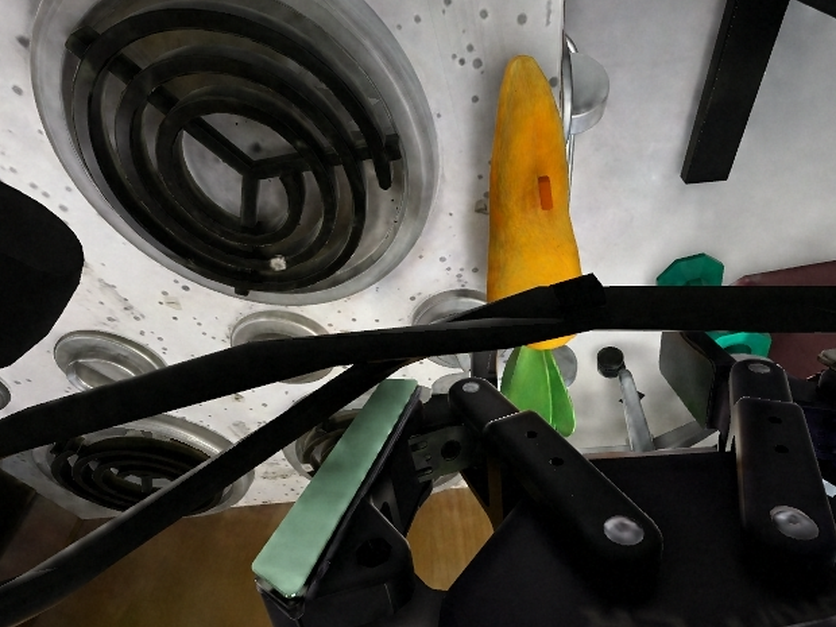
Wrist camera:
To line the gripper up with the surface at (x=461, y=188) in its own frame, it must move 2 inches up.
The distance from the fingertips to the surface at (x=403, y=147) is 4 inches.
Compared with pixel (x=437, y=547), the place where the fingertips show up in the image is higher.
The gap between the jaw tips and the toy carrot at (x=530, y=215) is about 2 inches.
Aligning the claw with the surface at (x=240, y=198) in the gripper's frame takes 5 inches left and 2 inches up.
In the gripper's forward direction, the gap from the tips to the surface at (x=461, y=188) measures 2 inches.
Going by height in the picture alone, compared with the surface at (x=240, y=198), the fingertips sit lower.
